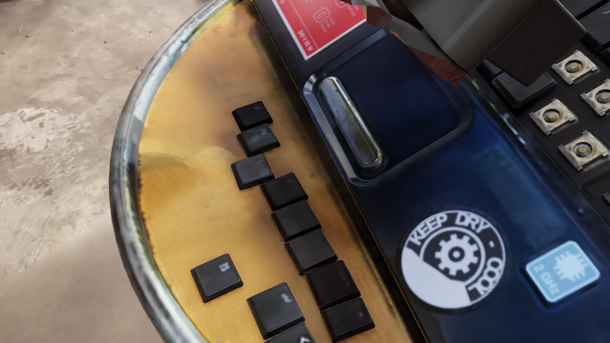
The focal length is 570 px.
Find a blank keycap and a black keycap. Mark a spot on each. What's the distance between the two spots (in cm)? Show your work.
Blank keycap: pixel (308, 256), depth ~ 23.7 cm
Black keycap: pixel (221, 280), depth ~ 23.3 cm
Difference across the image ~ 3.7 cm
Depth difference = 23.7 - 23.3 = 0.4 cm
Straight-line distance = sqrt(difference across the image**2 + depth difference**2) = sqrt(3.7**2 + 0.4**2) = 3.7 cm
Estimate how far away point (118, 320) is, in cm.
83.0
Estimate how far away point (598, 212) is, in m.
0.187
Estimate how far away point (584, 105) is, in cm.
20.7
